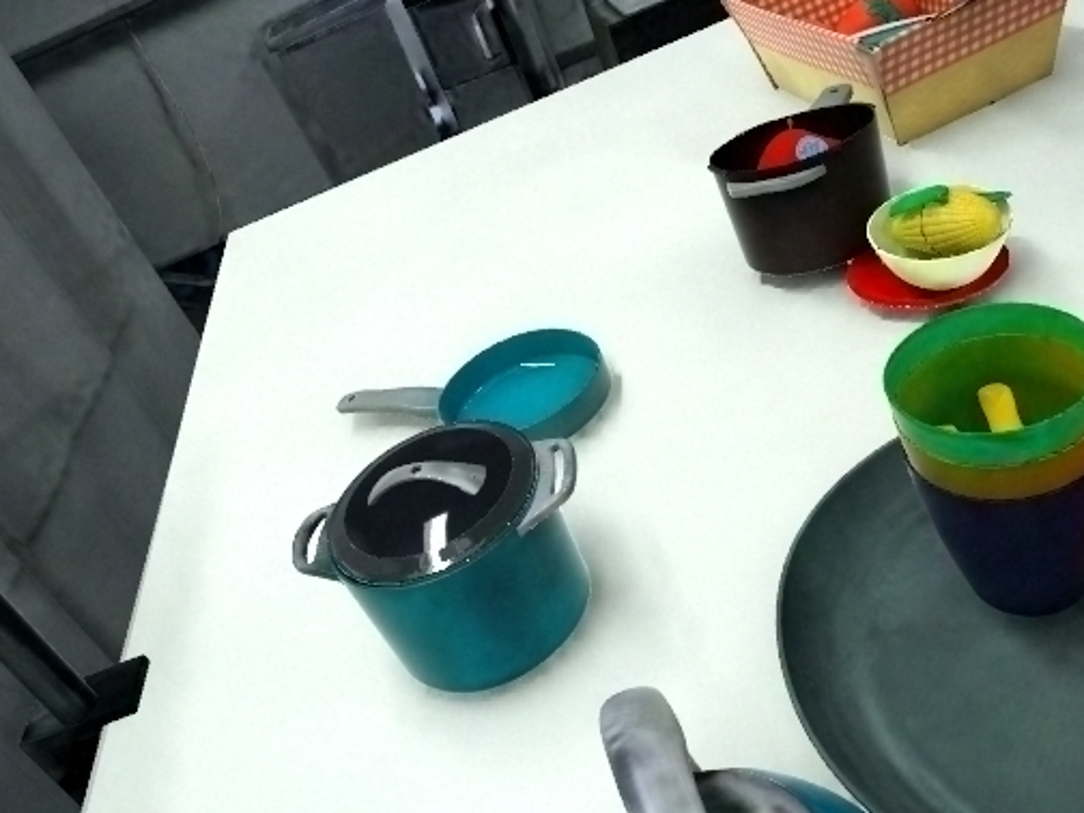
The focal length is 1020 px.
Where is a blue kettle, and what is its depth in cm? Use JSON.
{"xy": [646, 775], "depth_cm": 28.1}
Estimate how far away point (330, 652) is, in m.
0.563
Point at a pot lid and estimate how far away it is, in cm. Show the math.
Pixel: (435, 528)
Endpoints: (335, 561), (531, 444)
Apparent size = √((531 - 335)² + (561 - 444)²) = 228 px
Real size ≈ 10.9 cm
Depth = focal length · real size / apparent size = 1020 · 10.9 / 228 = 48.8 cm
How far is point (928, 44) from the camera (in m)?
0.748
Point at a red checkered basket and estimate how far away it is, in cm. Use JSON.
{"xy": [1007, 41], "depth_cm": 77.5}
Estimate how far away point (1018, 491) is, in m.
0.363
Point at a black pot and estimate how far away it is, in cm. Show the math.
Pixel: (852, 175)
Endpoints: (729, 218), (883, 155)
Apparent size = √((883 - 729)² + (218 - 155)²) = 166 px
Real size ≈ 10.6 cm
Depth = focal length · real size / apparent size = 1020 · 10.6 / 166 = 65.1 cm
